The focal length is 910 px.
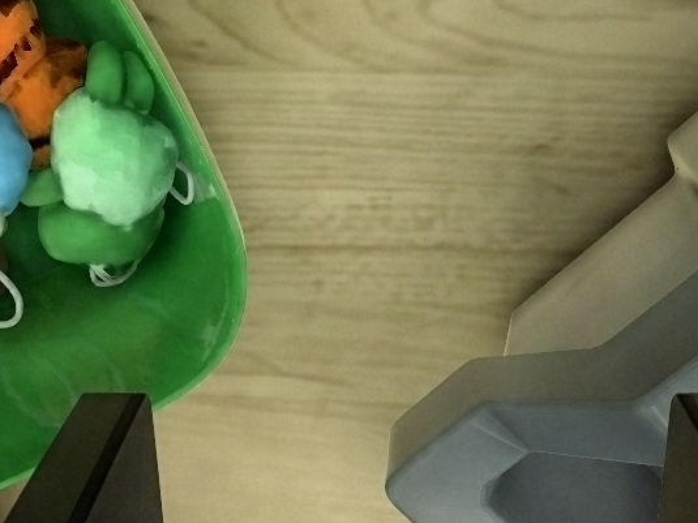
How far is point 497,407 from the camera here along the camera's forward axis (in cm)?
21.0

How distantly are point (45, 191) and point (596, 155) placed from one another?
185 mm

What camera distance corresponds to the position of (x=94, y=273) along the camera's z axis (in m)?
0.326

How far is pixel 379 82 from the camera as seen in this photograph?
31.7 cm

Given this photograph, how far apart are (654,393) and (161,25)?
22.9cm

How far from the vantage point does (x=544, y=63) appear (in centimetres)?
30.7

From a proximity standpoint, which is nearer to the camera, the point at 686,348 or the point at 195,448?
the point at 686,348

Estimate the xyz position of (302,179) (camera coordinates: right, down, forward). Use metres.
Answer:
(-0.017, -0.030, 0.333)

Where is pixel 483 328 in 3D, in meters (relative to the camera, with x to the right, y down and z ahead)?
(0.050, 0.025, 0.341)

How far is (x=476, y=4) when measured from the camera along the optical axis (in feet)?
0.998

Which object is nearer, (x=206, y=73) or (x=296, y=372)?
(x=206, y=73)

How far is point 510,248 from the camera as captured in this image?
329 mm

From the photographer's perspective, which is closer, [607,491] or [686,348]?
[686,348]

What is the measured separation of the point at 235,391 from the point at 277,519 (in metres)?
0.059

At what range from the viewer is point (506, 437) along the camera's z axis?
217mm

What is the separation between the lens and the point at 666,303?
0.177 metres

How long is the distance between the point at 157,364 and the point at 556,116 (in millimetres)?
157
